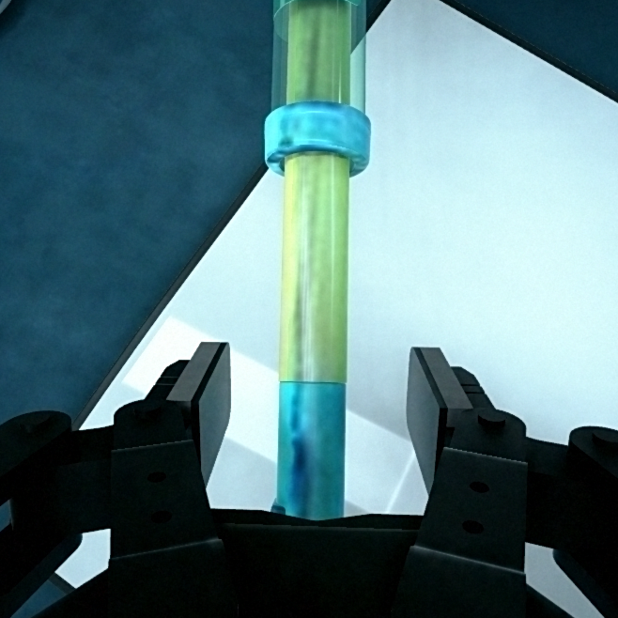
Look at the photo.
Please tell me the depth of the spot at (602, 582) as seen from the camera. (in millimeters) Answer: 101 millimeters
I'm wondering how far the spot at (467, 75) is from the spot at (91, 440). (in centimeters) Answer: 22.9 centimeters
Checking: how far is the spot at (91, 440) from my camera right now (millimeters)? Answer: 112 millimeters
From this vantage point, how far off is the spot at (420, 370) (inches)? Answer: 5.5 inches
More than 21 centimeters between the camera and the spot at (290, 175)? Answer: No
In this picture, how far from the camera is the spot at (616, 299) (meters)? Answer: 0.252 meters
